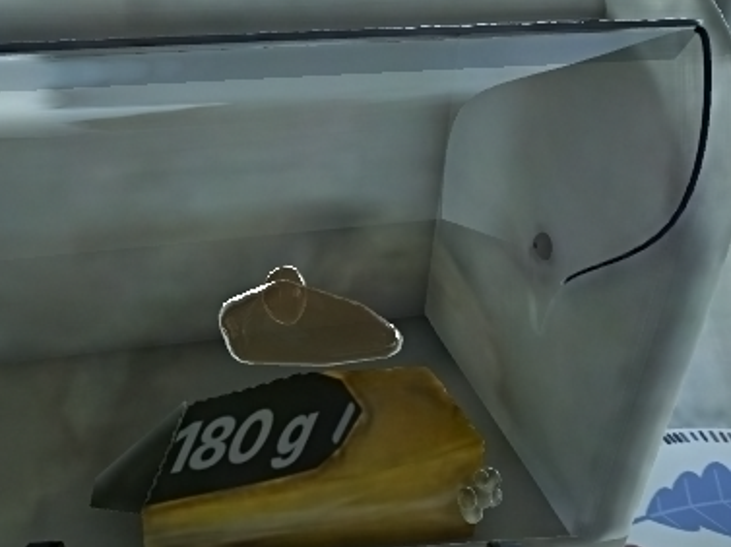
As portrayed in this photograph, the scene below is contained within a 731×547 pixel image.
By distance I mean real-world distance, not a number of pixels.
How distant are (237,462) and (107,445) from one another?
5.9 centimetres

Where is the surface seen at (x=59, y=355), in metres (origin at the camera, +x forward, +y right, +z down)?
(0.275, -0.114, 0.031)

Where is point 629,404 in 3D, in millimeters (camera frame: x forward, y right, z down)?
(198, 64, 32)

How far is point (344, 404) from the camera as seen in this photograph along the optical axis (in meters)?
0.22

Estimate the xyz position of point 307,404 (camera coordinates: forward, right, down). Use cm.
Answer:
(21.8, -1.7, 3.7)

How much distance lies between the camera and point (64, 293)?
0.26 m

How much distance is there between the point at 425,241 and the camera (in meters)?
0.30

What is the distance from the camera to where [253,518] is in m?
0.20

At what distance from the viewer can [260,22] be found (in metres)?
0.16

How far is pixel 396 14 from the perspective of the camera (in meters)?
0.17

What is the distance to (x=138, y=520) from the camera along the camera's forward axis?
0.707 feet

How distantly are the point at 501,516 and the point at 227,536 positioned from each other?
3.16 inches

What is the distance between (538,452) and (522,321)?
4.0cm

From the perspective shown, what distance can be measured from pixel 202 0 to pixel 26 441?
0.15 metres

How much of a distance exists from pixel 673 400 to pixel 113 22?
159mm

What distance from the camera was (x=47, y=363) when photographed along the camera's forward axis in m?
0.27

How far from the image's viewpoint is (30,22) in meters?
0.15
